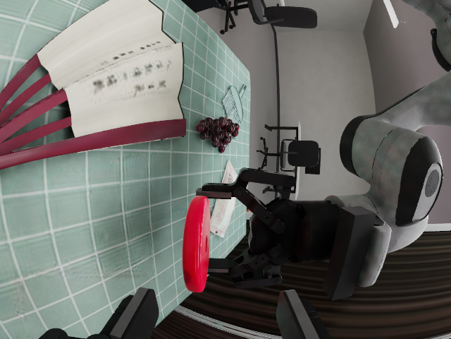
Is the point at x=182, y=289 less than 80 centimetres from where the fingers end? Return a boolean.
True
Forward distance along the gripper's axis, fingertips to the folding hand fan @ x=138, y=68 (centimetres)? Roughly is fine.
Close to 12 centimetres.
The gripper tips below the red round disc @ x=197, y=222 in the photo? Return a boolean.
True.
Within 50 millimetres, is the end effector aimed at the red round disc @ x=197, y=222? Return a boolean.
True
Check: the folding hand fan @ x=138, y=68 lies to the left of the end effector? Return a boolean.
True
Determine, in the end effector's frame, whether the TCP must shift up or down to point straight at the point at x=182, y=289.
Shift down.
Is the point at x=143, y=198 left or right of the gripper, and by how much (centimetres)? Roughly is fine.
Best guess: 11 centimetres to the left.
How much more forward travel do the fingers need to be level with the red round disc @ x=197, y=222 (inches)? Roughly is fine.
3 inches forward.
